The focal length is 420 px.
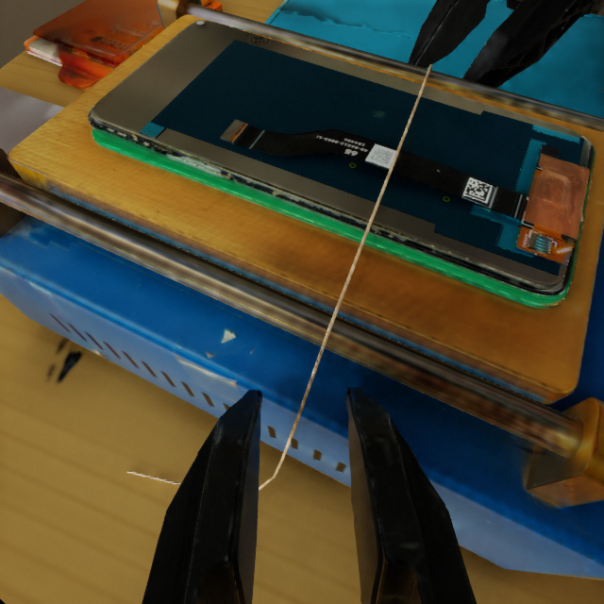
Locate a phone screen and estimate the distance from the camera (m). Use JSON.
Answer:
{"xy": [289, 116], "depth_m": 0.148}

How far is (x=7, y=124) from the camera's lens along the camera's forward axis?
0.300 m

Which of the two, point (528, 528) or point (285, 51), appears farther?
point (285, 51)

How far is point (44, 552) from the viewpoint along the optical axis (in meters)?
0.179

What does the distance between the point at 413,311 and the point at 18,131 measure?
0.315 meters

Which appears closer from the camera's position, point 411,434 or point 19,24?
point 411,434

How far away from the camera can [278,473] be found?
0.196 m

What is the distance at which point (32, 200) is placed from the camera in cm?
13.6

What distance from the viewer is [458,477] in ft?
0.385

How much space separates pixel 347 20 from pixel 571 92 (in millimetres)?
213

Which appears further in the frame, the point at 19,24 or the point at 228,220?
the point at 19,24

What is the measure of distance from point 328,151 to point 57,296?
108 millimetres

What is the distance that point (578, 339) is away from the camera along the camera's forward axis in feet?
0.368

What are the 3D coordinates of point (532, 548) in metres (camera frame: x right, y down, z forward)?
(0.070, 0.074, 0.128)

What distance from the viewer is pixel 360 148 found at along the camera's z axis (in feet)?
0.445

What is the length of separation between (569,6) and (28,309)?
0.274 metres

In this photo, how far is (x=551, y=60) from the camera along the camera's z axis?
14.91 inches

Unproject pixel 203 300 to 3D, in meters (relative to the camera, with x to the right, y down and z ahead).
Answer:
(-0.034, 0.000, 0.146)
